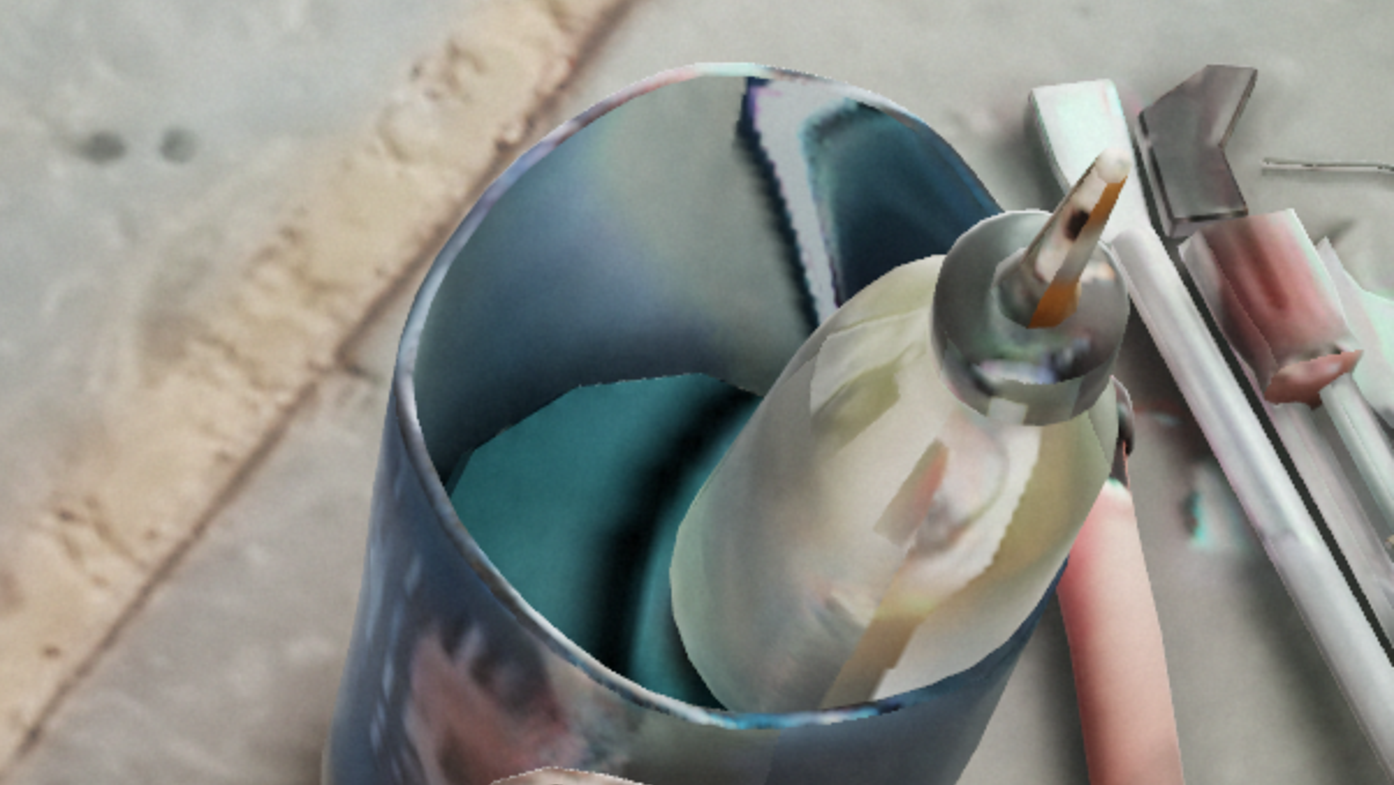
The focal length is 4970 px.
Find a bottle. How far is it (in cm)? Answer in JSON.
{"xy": [959, 367], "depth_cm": 64.0}
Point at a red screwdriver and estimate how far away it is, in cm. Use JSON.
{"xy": [1267, 267], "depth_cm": 85.9}
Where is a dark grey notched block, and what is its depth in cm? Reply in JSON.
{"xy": [1175, 121], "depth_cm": 89.5}
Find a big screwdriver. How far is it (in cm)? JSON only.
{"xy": [1235, 434], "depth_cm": 85.2}
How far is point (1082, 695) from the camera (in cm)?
82.4
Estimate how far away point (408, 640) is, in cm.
73.2
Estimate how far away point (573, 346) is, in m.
0.796
